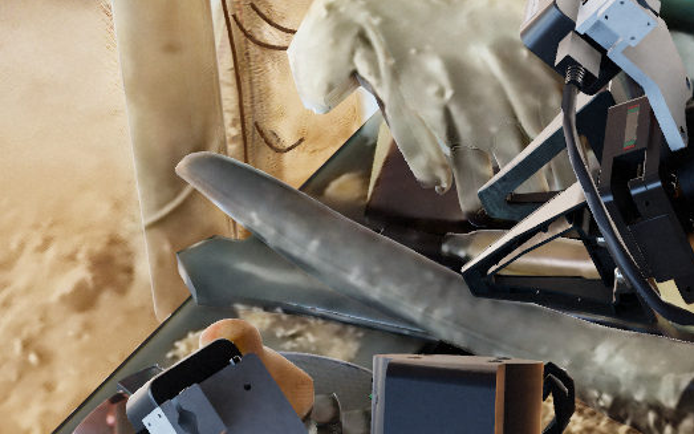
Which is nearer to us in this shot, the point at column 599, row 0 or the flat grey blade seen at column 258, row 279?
The point at column 599, row 0.

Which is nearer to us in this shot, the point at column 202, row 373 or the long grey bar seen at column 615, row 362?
The point at column 202, row 373.

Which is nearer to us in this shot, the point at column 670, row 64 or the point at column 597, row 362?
The point at column 670, row 64.

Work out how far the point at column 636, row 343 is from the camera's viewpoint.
It's about 1.3 m away.

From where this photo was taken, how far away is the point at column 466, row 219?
I'd say 1.4 m.

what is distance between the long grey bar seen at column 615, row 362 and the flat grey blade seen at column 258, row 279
Roughly 0.2 m.

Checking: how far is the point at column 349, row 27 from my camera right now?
Depth: 1.4 m.

